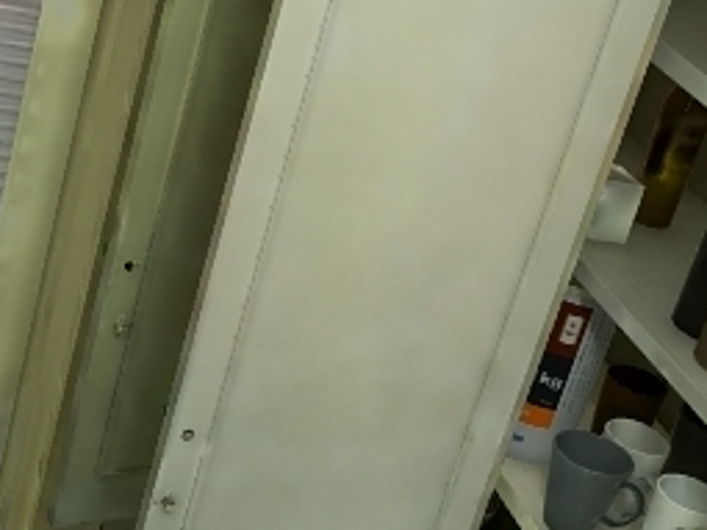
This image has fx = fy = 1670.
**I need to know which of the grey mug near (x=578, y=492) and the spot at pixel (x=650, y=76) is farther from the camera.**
the spot at pixel (x=650, y=76)

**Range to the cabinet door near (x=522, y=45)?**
~1.65 meters

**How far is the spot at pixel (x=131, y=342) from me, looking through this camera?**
~2.10 meters

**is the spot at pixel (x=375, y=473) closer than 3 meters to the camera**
yes

